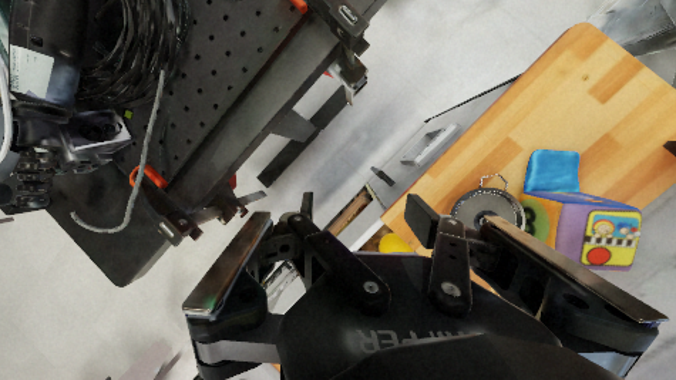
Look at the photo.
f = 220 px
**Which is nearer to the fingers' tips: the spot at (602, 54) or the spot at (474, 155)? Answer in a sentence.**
The spot at (474, 155) is nearest.

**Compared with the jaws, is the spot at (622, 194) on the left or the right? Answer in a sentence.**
For the spot at (622, 194), it's right.

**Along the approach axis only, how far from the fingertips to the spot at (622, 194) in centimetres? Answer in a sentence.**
The spot at (622, 194) is 13.7 cm ahead.

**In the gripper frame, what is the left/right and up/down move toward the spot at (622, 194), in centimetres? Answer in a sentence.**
It's 40.3 cm to the right and 5.6 cm down in the gripper's frame.

